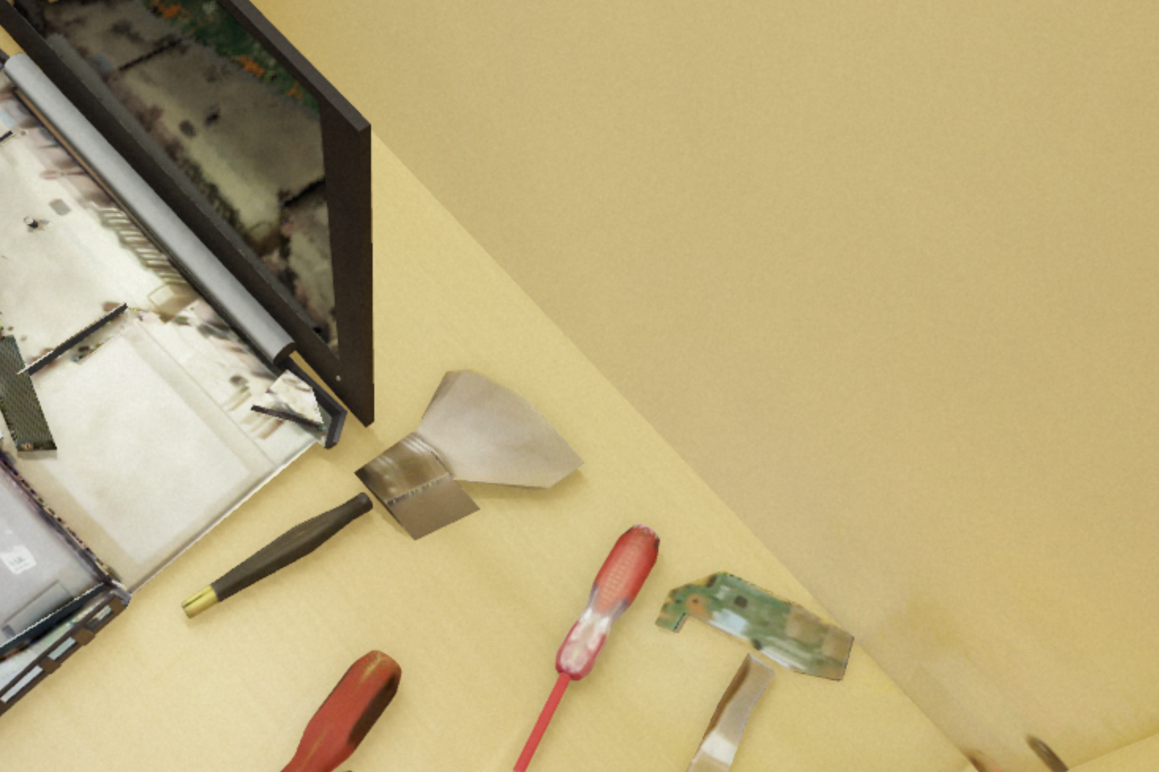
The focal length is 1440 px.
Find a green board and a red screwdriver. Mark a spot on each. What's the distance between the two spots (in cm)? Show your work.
Green board: at (738, 602), depth ≈ 75.0 cm
Red screwdriver: at (610, 584), depth ≈ 73.3 cm
Offset in the image plane ≈ 6.9 cm
Depth offset = 75.0 − 73.3 = 1.7 cm
Distance = √(offset in the image plane² + depth offset²) = √(6.9² + 1.7²) = 7.1 cm
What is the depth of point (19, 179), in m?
0.821
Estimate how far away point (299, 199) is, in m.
0.648
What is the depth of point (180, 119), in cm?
70.7
